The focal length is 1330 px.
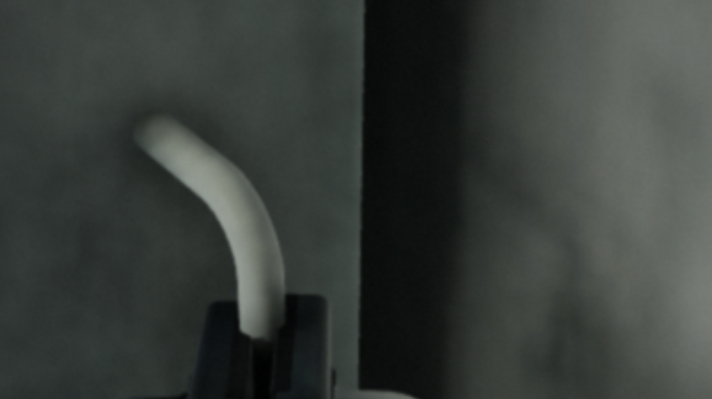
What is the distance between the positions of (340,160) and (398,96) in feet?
0.104

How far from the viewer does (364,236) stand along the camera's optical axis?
0.871ft

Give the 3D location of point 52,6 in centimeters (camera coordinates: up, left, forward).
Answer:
(2.5, 3.9, 17.0)

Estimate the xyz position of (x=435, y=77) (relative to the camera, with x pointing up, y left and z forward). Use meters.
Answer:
(0.021, -0.014, 0.229)

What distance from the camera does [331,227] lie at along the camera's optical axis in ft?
0.716

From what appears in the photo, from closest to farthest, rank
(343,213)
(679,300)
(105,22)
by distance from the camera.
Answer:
1. (105,22)
2. (679,300)
3. (343,213)

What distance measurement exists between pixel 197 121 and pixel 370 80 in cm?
6.0

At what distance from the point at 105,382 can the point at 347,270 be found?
0.046 metres

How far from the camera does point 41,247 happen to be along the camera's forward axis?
7.32 inches

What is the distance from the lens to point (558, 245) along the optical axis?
8.46 inches

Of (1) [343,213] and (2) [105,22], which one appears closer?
(2) [105,22]

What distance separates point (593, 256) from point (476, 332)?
0.040 m

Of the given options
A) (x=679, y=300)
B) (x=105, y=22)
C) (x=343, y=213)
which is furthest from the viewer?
(x=343, y=213)

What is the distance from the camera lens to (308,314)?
18.2 centimetres

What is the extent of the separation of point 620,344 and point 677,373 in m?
0.012

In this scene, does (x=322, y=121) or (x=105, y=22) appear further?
(x=322, y=121)

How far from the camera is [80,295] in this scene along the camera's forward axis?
19.4 cm

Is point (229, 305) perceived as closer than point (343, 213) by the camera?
Yes

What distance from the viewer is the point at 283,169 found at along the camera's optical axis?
206 mm

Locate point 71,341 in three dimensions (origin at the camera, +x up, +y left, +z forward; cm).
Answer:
(-2.1, 4.2, 19.7)

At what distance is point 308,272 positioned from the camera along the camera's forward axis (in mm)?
220

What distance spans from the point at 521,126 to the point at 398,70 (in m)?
0.032

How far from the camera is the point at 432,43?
226 mm
